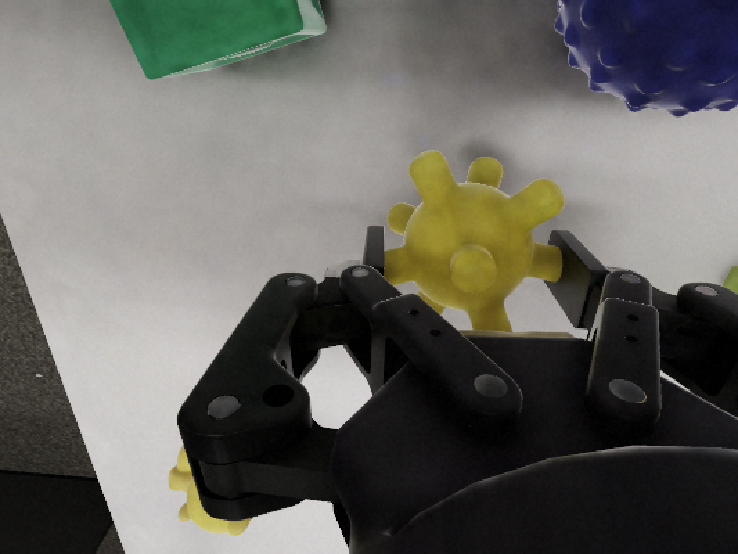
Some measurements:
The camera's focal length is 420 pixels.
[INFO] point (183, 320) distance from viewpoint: 25.1 cm.
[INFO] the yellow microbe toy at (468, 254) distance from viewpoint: 12.4 cm.
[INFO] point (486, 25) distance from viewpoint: 17.0 cm.
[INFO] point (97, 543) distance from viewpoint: 120.1 cm.
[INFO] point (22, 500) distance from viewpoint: 128.9 cm.
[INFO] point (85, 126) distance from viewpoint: 19.9 cm.
